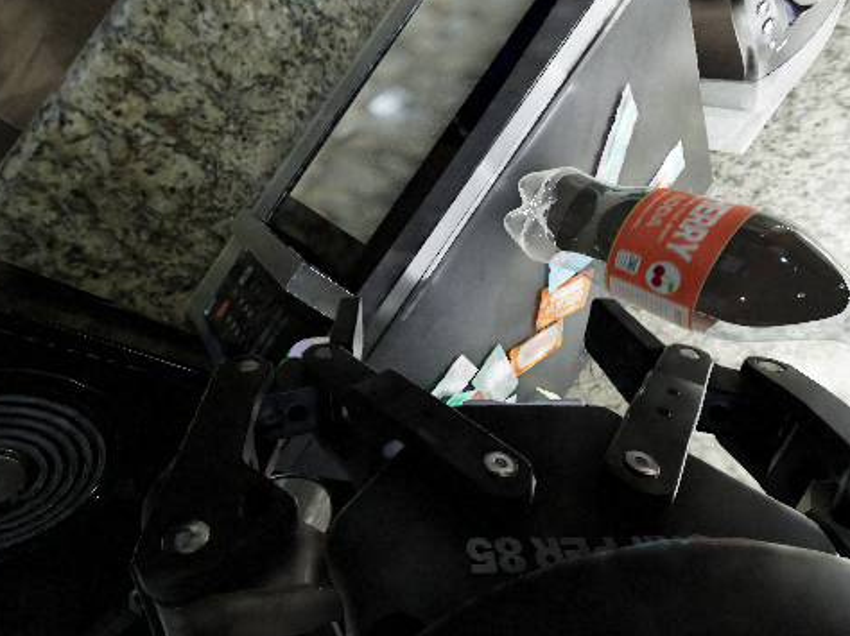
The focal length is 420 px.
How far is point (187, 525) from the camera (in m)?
0.066
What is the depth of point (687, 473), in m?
0.081
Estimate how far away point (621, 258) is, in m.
0.242
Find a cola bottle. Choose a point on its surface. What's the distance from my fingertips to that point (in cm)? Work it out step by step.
Where the fingertips would meet: pixel (471, 305), depth ≈ 17.3 cm
Cola bottle: pixel (581, 215), depth ≈ 26.6 cm
Forward = object depth − fingertip depth = 26.6 − 17.3 = 9.3 cm
Right of the fingertips ≈ 8.5 cm
Down from the fingertips ≈ -5.3 cm
Distance = √(forward² + right² + down²) = √(9.3² + 8.5² + (-5.3)²) = 13.7 cm
